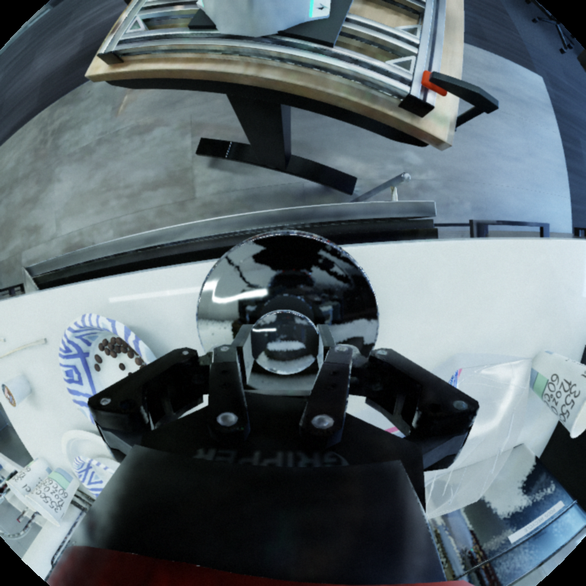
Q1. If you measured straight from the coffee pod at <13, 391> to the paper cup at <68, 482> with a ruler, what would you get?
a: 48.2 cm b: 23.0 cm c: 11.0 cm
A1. b

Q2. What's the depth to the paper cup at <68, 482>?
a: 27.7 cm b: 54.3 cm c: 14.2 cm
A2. a

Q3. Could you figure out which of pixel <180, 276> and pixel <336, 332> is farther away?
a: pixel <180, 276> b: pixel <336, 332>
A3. a

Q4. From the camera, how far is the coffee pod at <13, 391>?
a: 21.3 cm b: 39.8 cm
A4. a

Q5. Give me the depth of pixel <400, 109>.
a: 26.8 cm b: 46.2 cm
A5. a

